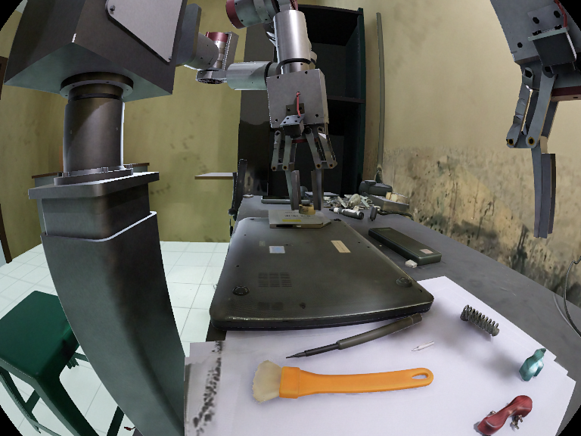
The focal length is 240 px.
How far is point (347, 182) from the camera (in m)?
1.241
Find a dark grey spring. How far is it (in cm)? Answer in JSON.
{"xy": [488, 328], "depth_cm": 16.1}
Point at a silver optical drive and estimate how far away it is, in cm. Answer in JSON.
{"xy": [318, 219], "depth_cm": 47.8}
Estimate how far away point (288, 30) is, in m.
0.274
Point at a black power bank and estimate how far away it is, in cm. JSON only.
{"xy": [383, 237], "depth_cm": 43.6}
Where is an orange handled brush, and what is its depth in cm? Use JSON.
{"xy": [265, 383], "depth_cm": 13.5}
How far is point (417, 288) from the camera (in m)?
0.237
